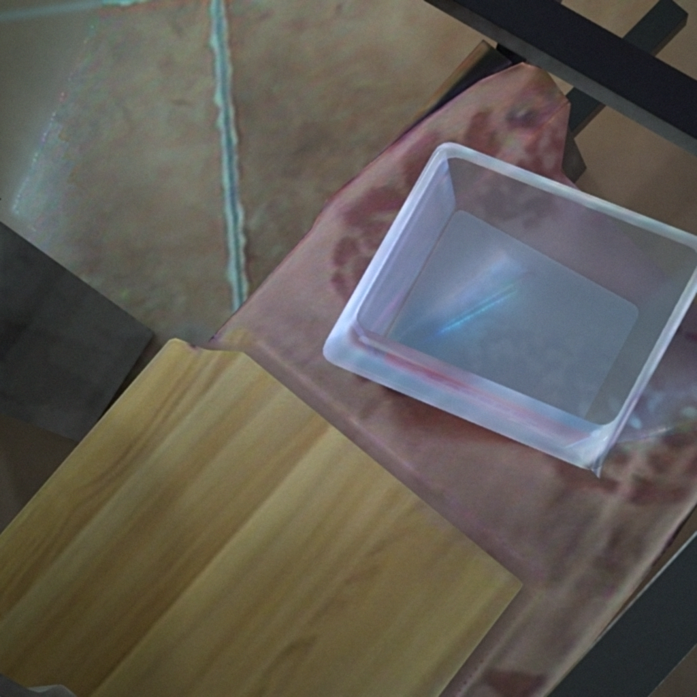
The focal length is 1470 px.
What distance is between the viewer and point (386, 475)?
1.05 m

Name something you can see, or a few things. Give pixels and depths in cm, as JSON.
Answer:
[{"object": "clear plastic storage box", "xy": [528, 346], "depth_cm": 106.4}]

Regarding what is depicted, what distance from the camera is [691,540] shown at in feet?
2.14

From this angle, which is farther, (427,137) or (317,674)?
(427,137)

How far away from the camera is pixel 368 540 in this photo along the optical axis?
104.4 centimetres

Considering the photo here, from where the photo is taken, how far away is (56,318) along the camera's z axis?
51.97 inches

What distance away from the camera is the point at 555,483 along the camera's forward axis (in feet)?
3.43

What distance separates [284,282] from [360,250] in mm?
62

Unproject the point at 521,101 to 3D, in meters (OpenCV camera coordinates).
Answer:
(0.130, -0.185, 1.099)

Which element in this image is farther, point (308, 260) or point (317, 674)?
point (308, 260)

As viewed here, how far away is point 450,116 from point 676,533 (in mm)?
348

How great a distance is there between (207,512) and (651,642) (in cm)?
47.9

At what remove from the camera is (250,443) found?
3.503 feet

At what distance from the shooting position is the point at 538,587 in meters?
1.03

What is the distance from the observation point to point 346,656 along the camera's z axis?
1031 millimetres

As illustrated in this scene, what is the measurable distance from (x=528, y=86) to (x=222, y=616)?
1.480ft

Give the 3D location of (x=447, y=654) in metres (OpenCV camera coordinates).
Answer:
(0.069, 0.213, 1.022)
